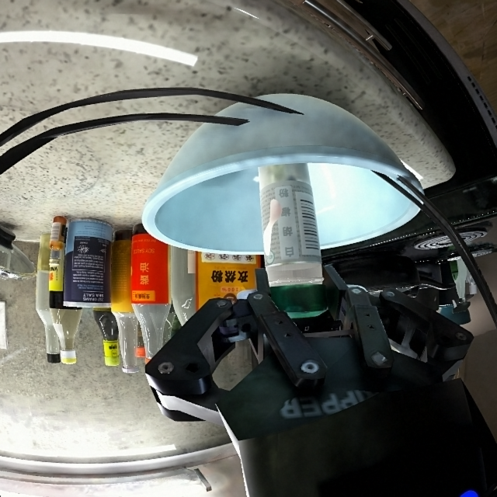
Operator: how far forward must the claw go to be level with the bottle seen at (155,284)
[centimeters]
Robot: about 17.7 centimeters
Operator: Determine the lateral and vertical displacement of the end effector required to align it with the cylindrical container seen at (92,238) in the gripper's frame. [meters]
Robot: 0.274 meters to the left, 0.019 meters down
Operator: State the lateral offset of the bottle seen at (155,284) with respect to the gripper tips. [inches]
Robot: 6.9 inches to the left
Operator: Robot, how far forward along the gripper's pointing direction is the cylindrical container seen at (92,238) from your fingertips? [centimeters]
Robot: about 17.1 centimeters
